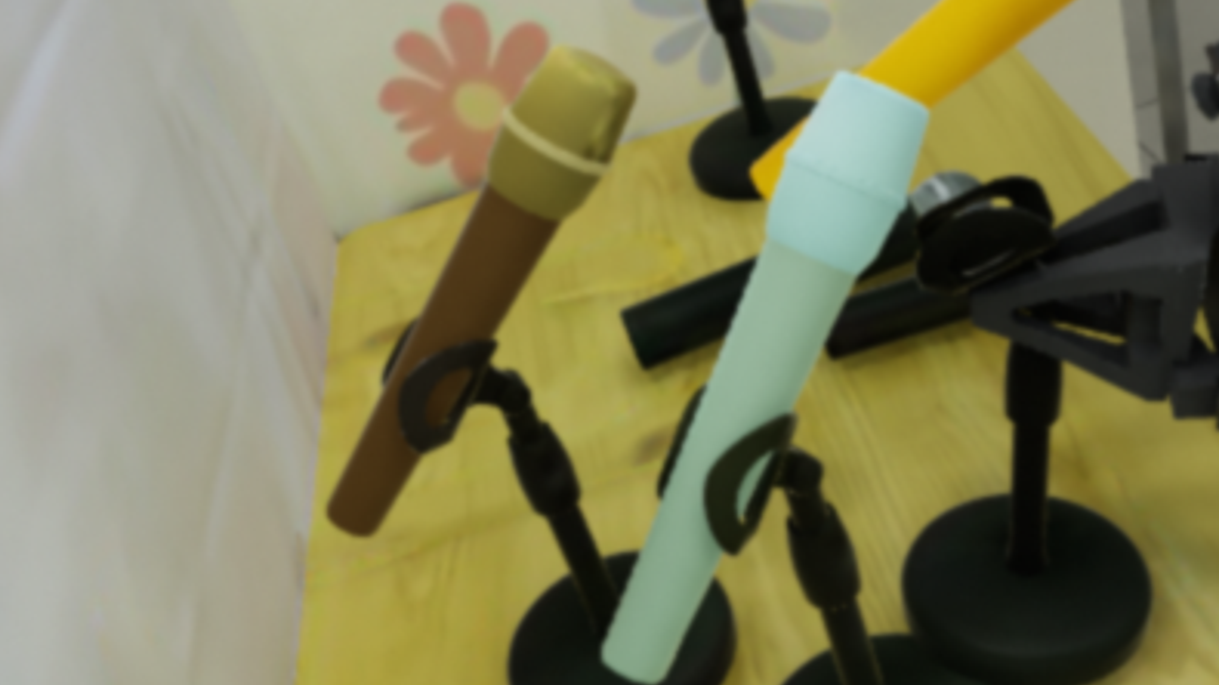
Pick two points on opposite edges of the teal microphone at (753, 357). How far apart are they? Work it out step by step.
Actual size ≈ 21.7 cm
Opposite edges: (601, 655), (892, 89)
Apparent size = √((892 − 601)² + (655 − 89)²) = 636 px
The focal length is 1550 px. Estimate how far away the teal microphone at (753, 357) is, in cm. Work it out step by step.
Distance = focal length × actual size / apparent size = 1550 × 21.7 / 636 = 52.9 cm
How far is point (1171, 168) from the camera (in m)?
0.604
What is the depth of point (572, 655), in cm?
71.2
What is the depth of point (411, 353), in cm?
60.6
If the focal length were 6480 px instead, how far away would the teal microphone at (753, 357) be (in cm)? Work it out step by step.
Distance = focal length × actual size / apparent size = 6480 × 21.7 / 636 = 221.1 cm
